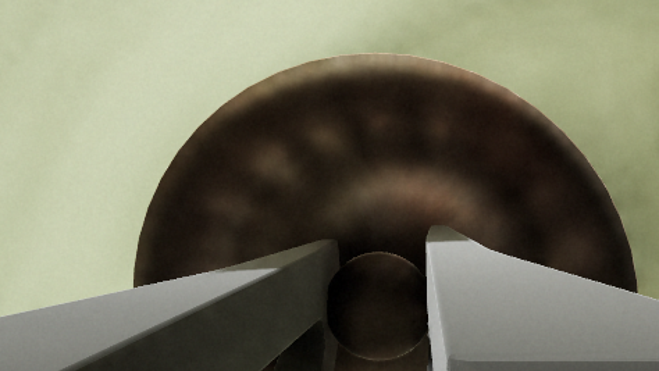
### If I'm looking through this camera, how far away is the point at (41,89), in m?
About 0.108 m.

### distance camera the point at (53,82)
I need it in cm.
About 10.9 cm.

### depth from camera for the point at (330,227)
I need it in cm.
About 11.2 cm.

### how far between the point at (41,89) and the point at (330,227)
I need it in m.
About 0.048 m.

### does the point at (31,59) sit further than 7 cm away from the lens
Yes.

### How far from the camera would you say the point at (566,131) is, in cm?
About 14.4 cm.

